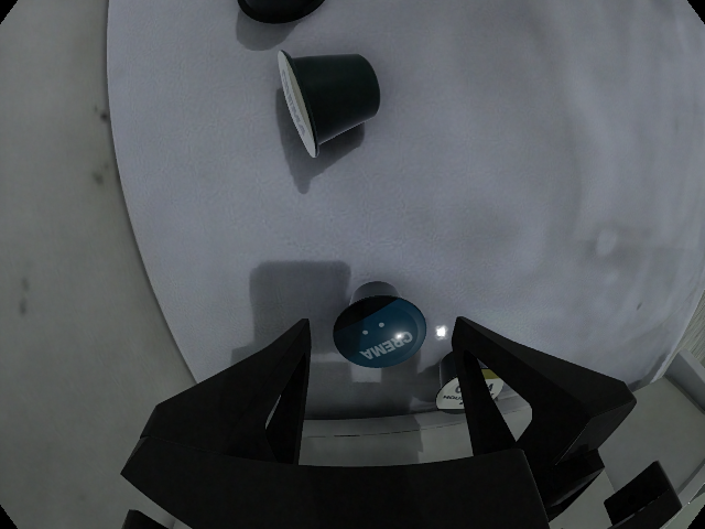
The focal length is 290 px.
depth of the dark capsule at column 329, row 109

~0.077 metres.

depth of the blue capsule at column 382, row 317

~0.112 metres.

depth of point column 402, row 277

~0.135 metres.

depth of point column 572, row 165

~0.109 metres.

